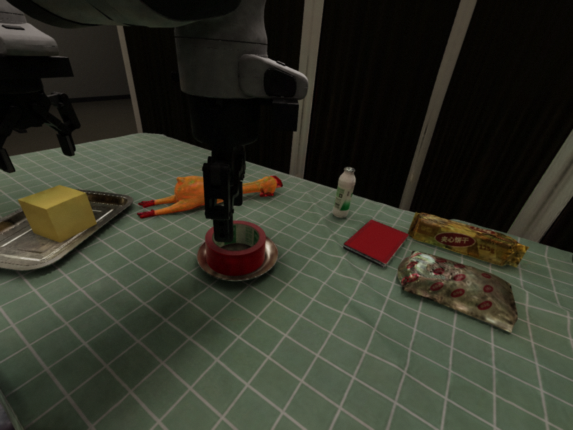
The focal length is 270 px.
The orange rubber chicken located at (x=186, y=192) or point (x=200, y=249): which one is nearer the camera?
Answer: point (x=200, y=249)
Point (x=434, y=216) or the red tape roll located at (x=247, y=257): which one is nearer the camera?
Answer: red tape roll located at (x=247, y=257)
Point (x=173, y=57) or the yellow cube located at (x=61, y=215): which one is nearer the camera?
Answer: yellow cube located at (x=61, y=215)
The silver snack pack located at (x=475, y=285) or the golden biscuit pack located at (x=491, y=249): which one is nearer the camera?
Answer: silver snack pack
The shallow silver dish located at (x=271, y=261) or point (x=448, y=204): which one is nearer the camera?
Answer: shallow silver dish located at (x=271, y=261)
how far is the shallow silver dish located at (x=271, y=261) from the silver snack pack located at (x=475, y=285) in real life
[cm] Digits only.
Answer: 32.0
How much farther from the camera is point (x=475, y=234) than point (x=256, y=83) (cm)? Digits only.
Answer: 27.0
